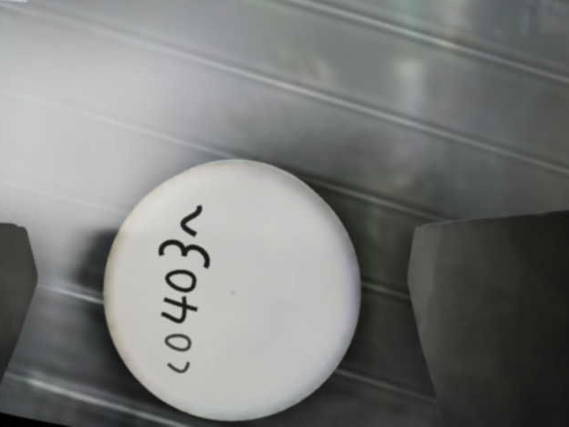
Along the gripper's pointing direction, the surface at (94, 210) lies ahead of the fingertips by 1.5 cm.
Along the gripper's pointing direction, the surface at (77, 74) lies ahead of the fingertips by 3.0 cm.
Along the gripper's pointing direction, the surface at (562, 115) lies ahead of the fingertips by 2.7 cm.
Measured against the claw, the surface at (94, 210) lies left.
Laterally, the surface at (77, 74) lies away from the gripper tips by 2.7 cm left.
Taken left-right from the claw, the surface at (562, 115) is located 6.1 cm right.
